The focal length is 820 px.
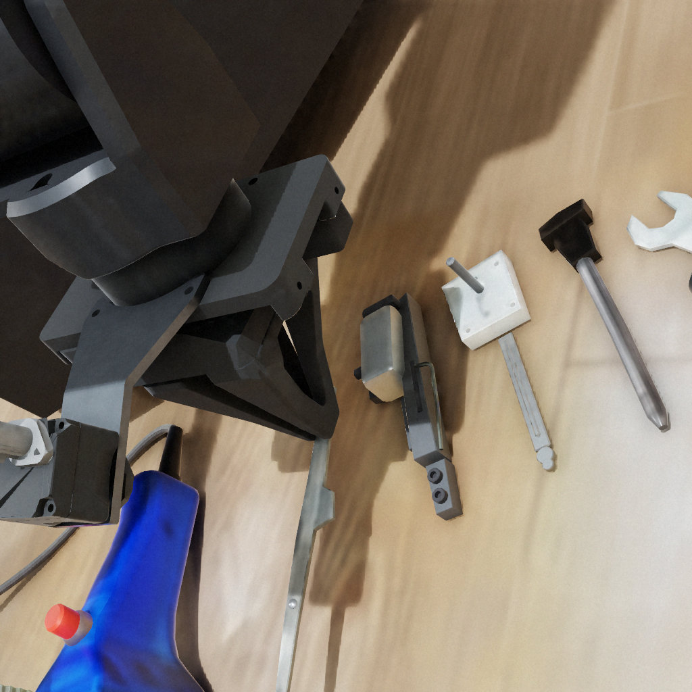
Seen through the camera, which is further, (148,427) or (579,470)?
(148,427)

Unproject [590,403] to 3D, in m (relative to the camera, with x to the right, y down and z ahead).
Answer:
(0.090, 0.021, 0.301)

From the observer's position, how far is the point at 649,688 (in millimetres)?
243

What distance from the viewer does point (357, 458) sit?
1.182 feet

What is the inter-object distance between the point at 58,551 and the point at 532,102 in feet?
1.165

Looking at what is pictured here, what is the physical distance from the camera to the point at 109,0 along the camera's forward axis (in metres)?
0.210

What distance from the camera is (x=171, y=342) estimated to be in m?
0.267

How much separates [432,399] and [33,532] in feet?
0.942

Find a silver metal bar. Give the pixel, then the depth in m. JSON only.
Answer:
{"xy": [316, 491], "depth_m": 0.321}

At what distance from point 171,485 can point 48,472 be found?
19.2cm

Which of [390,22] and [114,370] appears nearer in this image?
[114,370]

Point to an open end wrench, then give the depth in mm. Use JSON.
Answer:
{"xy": [651, 236], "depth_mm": 315}

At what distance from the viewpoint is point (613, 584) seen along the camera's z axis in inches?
10.42

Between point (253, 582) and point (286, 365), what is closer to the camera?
point (286, 365)

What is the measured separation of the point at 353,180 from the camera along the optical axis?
1.524ft

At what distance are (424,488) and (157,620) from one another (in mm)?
128

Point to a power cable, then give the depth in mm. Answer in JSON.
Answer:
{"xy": [16, 578], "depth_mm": 468}

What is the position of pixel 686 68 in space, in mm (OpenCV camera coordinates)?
(146, -119, 351)

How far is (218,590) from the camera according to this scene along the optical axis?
374 mm

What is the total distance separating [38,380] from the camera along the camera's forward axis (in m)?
0.436
